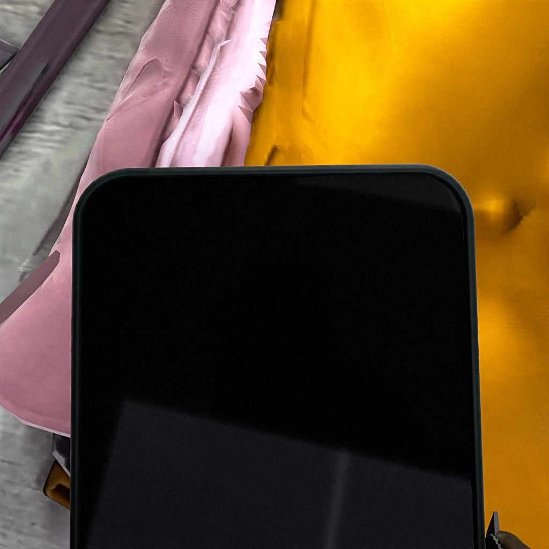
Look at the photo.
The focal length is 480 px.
[request] How far away from the viewer does the spot at column 321, row 347 sit?
[1] 6.2 cm [2] 19.2 cm [3] 9.0 cm [4] 13.1 cm
[reply] [3]
[request] So how far away from us is the spot at column 484, row 10 in this picture?
[1] 19.7 cm [2] 127.4 cm [3] 68.4 cm [4] 36.7 cm
[reply] [1]
[request] For this image, determine the depth of the spot at column 78, row 534.
[1] 19.4 cm [2] 28.7 cm [3] 13.1 cm [4] 8.8 cm
[reply] [4]
[request] Distance, the spot at column 44, row 468 to the spot at column 327, row 110?
[1] 5.6 cm [2] 11.3 cm [3] 2.8 cm [4] 22.9 cm
[reply] [4]
[request] Would you say the spot at column 327, row 110 or the spot at column 150, row 498 is farther from the camera?
[1] the spot at column 150, row 498 [2] the spot at column 327, row 110
[reply] [2]
[request] Say the depth of the spot at column 393, row 473.
[1] 12.5 cm [2] 8.9 cm
[reply] [2]
